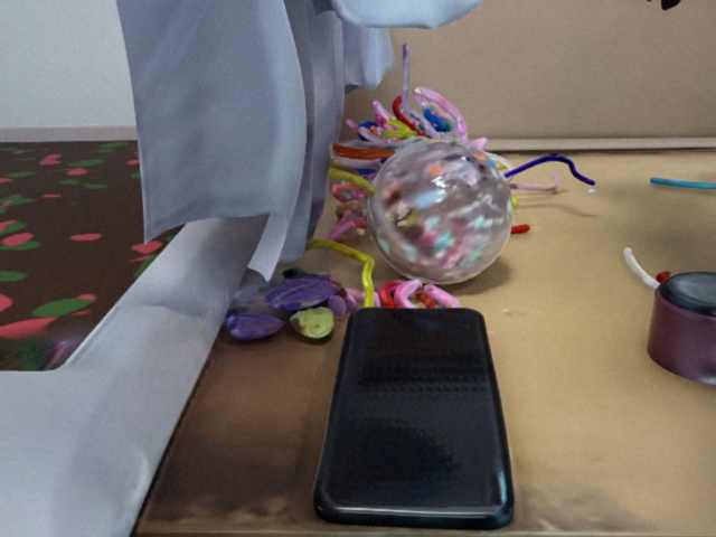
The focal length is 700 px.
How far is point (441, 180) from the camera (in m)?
0.461
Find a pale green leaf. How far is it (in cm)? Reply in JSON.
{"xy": [317, 321], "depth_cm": 43.0}
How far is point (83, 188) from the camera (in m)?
0.765
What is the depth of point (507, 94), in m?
1.032
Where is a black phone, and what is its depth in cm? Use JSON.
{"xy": [432, 424], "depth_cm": 31.9}
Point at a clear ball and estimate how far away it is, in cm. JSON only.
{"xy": [424, 227], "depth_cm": 46.2}
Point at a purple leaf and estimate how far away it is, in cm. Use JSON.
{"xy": [303, 289], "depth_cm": 46.0}
